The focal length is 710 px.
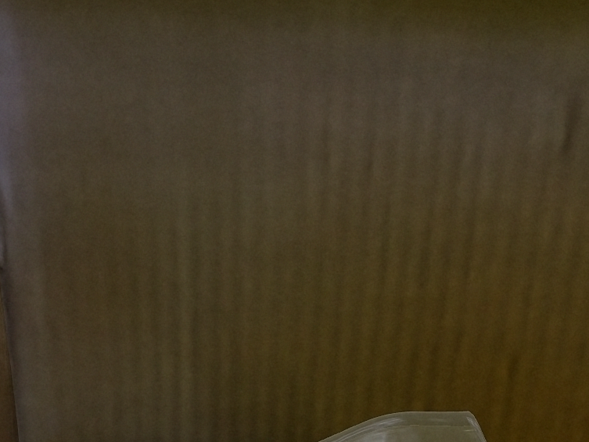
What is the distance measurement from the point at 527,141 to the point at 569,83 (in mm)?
12

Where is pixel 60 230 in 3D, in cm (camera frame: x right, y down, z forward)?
(-4.4, 0.2, 13.8)

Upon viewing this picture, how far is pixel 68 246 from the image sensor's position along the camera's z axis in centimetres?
13.8

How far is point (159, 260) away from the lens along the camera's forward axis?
5.43 inches

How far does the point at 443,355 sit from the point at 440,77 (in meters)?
0.054

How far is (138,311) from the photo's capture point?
0.141m

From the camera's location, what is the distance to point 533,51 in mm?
123

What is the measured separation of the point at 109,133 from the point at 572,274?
9.1cm

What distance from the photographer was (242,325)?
0.459 feet

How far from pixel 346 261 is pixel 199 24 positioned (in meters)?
0.050

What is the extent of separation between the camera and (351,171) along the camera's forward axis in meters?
0.131

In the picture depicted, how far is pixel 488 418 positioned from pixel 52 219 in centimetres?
9.5

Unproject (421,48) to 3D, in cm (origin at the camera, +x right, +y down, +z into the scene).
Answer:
(2.2, -3.0, 12.5)

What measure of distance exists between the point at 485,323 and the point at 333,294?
31 mm

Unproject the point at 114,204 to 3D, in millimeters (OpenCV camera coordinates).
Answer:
(-34, -3, 136)

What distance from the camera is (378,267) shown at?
0.444 feet

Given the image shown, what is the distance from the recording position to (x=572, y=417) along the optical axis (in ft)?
0.459

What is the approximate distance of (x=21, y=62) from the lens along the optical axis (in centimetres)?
13.0
